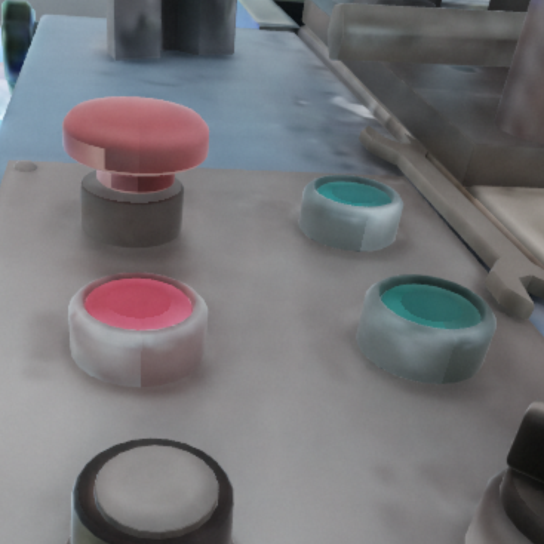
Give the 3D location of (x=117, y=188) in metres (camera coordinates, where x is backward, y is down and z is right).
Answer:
(-0.201, -0.022, -0.042)

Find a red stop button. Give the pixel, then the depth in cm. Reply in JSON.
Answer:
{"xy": [113, 138], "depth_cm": 18.7}

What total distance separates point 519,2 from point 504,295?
0.25 metres

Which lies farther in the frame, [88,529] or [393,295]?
[393,295]

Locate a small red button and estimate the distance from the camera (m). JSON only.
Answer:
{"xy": [138, 295], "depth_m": 0.159}

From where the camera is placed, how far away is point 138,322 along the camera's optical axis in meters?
0.15

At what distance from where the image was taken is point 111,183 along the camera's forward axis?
20.1 cm

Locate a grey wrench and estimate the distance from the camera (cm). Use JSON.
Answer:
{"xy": [510, 269], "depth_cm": 20.9}

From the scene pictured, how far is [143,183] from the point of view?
201 millimetres

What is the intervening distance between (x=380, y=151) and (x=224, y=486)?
0.21 metres

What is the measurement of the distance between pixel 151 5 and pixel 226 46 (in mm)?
51

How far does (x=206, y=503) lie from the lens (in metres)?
0.09

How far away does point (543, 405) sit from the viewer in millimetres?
111

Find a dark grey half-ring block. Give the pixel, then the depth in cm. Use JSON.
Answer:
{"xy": [160, 17], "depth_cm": 40.4}

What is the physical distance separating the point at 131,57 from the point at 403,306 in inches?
11.06

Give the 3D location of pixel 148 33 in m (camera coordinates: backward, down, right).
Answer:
(-0.403, -0.123, -0.066)

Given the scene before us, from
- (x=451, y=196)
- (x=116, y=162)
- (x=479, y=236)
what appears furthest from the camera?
(x=451, y=196)

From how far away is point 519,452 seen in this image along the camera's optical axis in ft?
0.36

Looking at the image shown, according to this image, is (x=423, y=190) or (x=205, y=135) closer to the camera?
(x=205, y=135)

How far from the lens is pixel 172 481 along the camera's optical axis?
97 millimetres

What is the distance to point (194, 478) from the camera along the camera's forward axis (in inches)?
3.87
